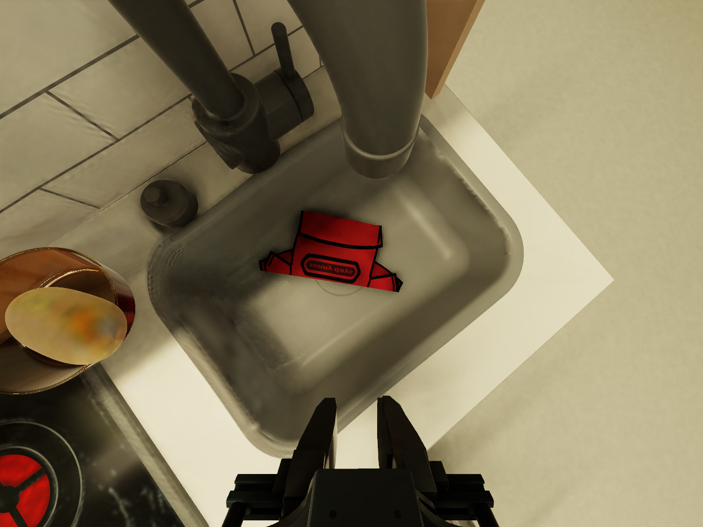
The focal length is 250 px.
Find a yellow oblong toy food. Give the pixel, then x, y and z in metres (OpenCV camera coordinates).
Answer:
(75, 313), at (-0.142, 0.026, 0.126)

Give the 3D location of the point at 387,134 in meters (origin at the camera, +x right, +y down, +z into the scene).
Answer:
(0.009, -0.032, 0.062)

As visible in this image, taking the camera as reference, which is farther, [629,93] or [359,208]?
[629,93]

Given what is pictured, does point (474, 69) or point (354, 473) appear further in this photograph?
point (474, 69)

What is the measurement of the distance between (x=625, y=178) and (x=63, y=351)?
150.5 cm

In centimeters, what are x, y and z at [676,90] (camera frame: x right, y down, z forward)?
(132.8, -70.5, 100.3)

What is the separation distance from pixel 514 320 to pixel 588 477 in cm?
113.7

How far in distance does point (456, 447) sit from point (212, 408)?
3.055ft

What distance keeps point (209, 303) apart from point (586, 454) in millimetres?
1256

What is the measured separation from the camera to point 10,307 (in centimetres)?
14.6

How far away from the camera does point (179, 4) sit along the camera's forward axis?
0.281ft

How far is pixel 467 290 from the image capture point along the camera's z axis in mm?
198

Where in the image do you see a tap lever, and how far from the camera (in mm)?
(290, 73), 146 mm

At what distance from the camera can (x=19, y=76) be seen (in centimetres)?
10.4

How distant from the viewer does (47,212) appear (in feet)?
0.52

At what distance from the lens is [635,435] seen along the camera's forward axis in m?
0.84

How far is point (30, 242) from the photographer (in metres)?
0.17

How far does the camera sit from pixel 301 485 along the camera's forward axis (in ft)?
0.29
